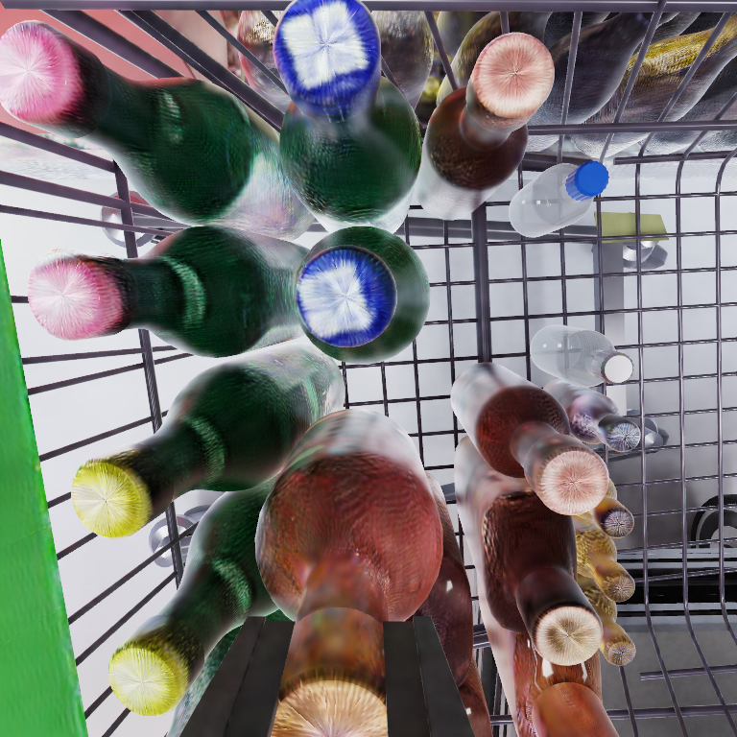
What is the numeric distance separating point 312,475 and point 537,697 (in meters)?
0.17

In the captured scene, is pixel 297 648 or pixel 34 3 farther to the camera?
pixel 34 3

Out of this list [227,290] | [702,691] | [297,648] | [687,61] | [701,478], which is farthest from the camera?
[687,61]

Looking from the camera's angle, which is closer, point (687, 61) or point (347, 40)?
point (347, 40)

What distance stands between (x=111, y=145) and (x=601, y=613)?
1.103 ft

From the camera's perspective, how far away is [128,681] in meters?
0.18

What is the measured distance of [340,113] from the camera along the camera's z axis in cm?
14.9

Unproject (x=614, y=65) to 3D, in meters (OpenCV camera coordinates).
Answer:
(0.226, -0.278, 0.480)

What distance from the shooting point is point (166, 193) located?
0.22 m

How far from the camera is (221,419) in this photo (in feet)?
0.73

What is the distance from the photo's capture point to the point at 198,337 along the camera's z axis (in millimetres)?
225

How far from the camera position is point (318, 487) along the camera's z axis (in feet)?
0.59

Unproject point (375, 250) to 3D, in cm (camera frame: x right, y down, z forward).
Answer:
(0.3, -4.6, 20.4)

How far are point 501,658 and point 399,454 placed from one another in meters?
0.17

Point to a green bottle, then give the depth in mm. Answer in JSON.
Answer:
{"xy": [273, 399], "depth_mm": 247}

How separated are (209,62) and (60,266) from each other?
0.14 metres

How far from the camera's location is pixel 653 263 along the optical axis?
725 mm

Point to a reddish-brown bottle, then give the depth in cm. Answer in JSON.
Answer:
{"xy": [344, 552], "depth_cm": 16.2}

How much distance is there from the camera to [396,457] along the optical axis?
0.20 meters
